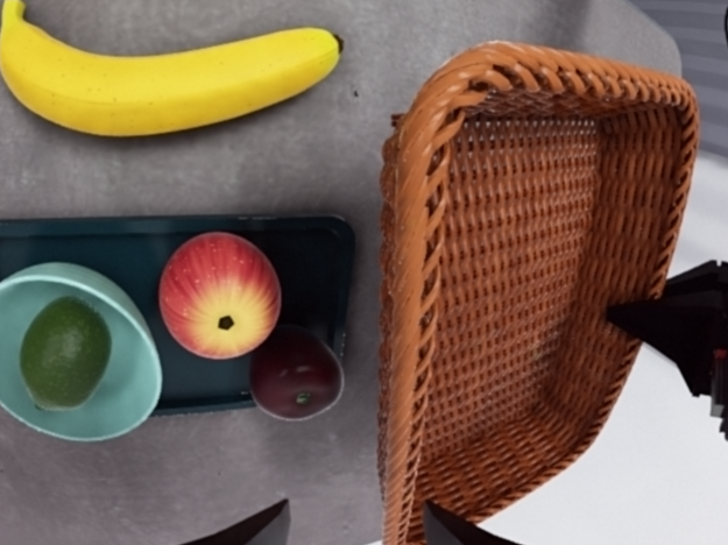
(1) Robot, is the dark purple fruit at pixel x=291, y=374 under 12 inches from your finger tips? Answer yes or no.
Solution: yes
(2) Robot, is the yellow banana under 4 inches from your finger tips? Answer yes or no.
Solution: no
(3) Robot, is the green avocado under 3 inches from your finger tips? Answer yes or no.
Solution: no
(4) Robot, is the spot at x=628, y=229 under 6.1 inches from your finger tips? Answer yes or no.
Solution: no
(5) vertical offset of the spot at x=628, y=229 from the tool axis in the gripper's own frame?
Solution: 3.6 inches up
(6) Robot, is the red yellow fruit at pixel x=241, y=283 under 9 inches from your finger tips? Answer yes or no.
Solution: yes
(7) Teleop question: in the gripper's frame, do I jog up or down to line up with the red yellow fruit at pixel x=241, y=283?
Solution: up
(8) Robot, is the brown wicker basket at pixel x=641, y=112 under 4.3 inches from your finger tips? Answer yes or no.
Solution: no
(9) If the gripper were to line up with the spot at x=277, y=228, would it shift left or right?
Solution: left
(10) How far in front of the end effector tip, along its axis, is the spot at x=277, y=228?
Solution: about 5.6 inches
